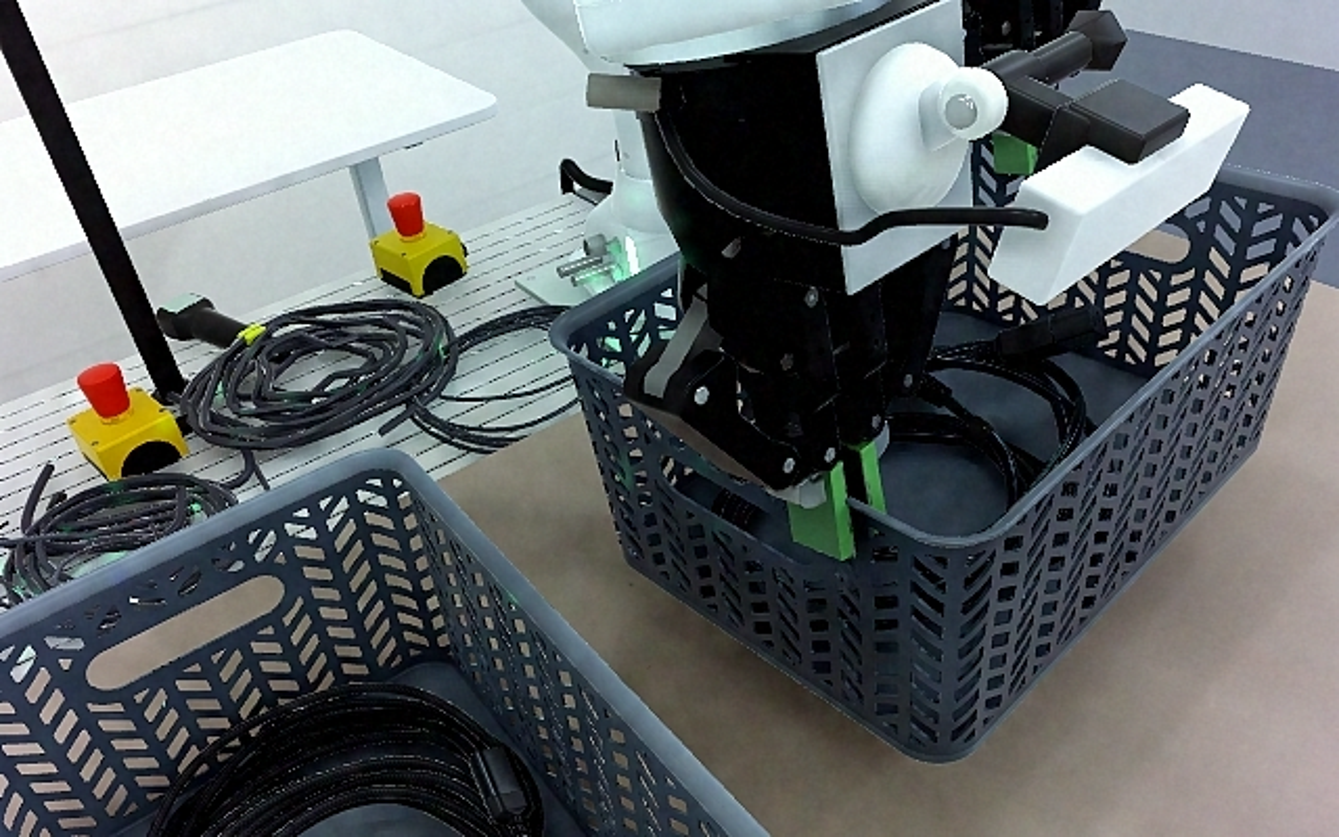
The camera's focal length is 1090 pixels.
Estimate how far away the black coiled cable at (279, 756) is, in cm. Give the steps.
Physical size ≈ 12.8 cm
Edges: (169, 788), (458, 707)
Size in pixels = √((458 - 169)² + (788 - 707)²) = 300 px
Depth = focal length × physical size / size in pixels = 1090 × 12.8 / 300 = 46.5 cm
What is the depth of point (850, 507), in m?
0.366
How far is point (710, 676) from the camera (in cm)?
53.8
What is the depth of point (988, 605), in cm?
37.6
